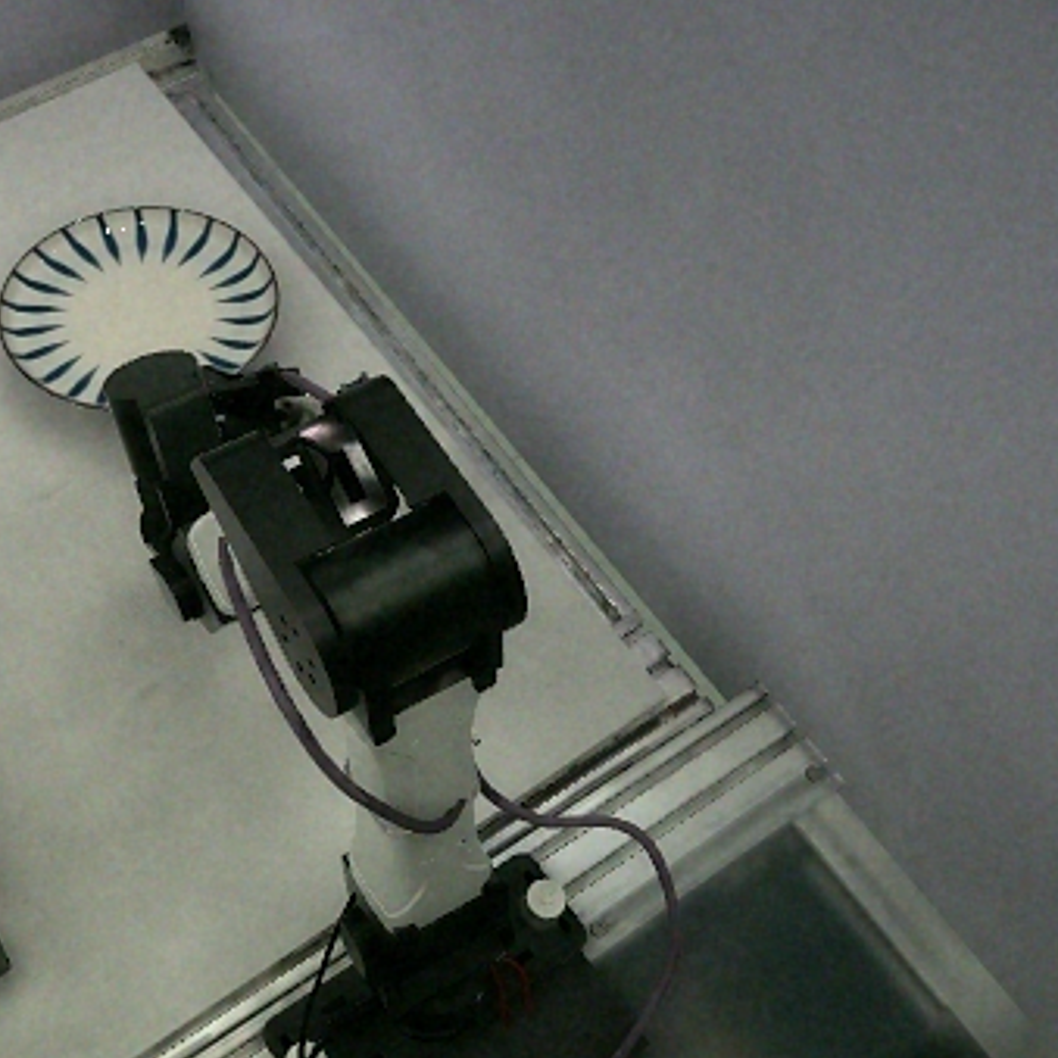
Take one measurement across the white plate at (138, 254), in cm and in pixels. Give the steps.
True size ≈ 20.5 cm
Opposite edges: (0, 342), (271, 262)
Size in the image = sqrt((271 - 0)^2 + (342 - 262)^2) = 283 px
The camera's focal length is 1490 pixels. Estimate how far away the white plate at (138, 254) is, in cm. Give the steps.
Depth = focal length * true size / size in the image = 1490 * 20.5 / 283 = 107.9 cm
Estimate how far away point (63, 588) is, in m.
1.035
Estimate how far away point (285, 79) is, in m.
1.196
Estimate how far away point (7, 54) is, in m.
1.224
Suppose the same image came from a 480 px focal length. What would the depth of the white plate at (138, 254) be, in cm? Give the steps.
Depth = focal length * true size / size in the image = 480 * 20.5 / 283 = 34.8 cm
